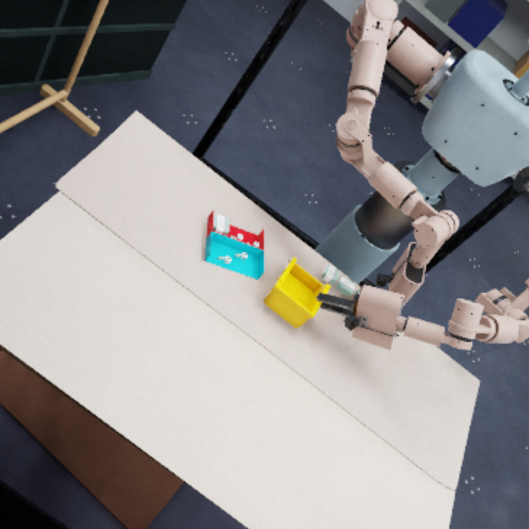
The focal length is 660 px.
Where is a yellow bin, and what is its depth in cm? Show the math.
Pixel: (300, 284)
Edge pixels: (276, 279), (317, 311)
Apparent size = √((317 - 276)² + (311 - 279)²) = 52 px
Physical size ≈ 12.0 cm
Distance from the camera = focal length · physical size / apparent size = 660 · 12.0 / 52 = 152.3 cm
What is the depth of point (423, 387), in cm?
169.0
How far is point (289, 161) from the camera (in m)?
3.377
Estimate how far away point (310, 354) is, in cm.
154.7
